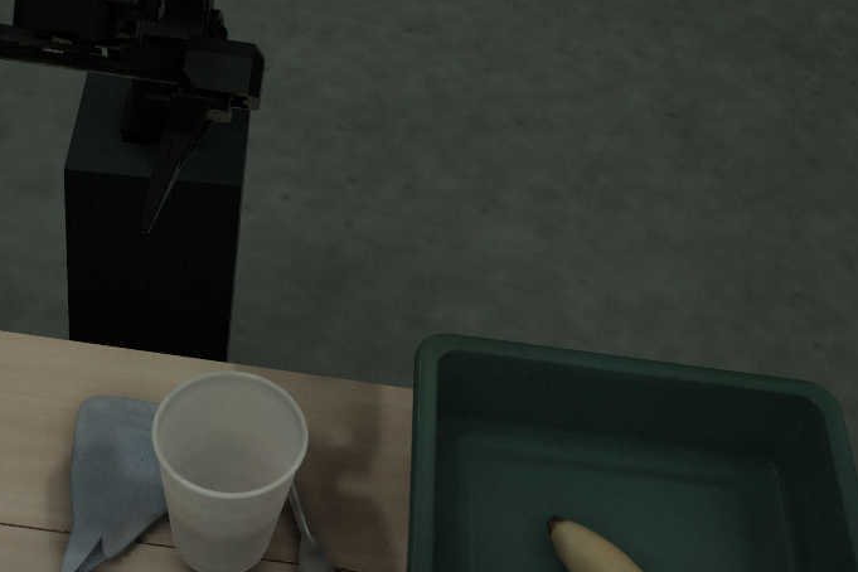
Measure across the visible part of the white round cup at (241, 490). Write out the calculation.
Real size ≈ 12.2 cm
Endpoints: (216, 371), (257, 561)
Size in the image = sqrt((257 - 216)^2 + (561 - 371)^2) = 194 px
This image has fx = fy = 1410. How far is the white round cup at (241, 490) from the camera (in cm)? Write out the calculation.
Distance = focal length * real size / size in the image = 1410 * 12.2 / 194 = 88.7 cm
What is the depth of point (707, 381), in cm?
92.2
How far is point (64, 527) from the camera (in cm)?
87.3
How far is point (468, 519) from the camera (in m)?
0.905
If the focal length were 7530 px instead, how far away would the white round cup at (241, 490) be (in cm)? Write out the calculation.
Distance = focal length * real size / size in the image = 7530 * 12.2 / 194 = 473.5 cm
